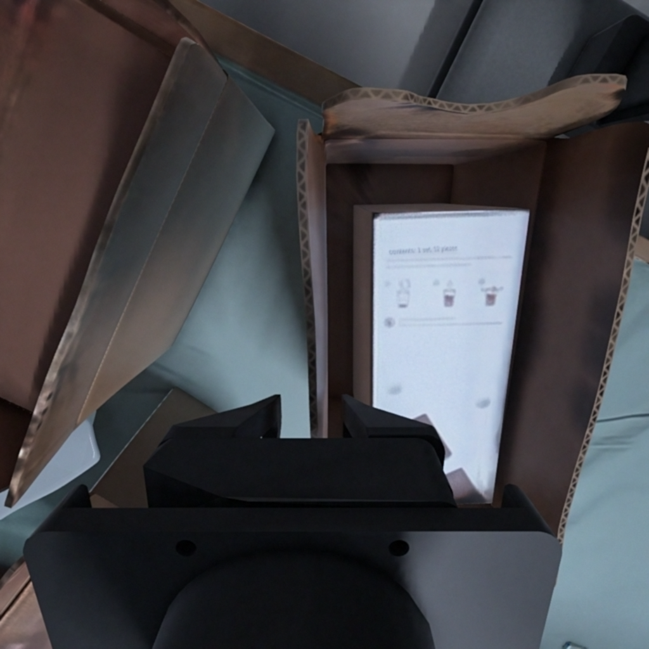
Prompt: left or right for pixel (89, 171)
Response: Left.

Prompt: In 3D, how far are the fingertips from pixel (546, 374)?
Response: 4 inches.

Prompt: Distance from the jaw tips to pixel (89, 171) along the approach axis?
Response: 1 inch.

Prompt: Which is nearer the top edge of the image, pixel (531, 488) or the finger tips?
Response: The finger tips are nearer the top of the image than pixel (531, 488).

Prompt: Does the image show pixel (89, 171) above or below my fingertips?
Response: Pixel (89, 171) appears above the fingertips in the image.

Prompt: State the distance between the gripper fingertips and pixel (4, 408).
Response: 7 inches.

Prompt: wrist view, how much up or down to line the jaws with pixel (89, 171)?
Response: 4 inches up.

